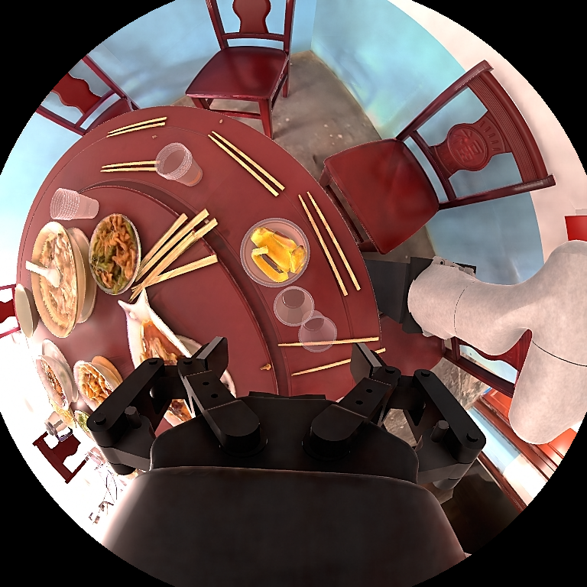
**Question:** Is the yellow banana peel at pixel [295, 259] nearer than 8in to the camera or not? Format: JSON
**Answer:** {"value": false}

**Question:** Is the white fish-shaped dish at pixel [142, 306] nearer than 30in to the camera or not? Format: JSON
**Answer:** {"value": true}

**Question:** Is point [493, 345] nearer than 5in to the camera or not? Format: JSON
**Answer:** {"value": false}

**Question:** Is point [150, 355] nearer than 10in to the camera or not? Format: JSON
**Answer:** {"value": false}

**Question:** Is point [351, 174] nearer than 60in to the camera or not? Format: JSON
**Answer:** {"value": true}

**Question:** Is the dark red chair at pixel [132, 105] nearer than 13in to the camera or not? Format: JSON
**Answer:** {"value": false}

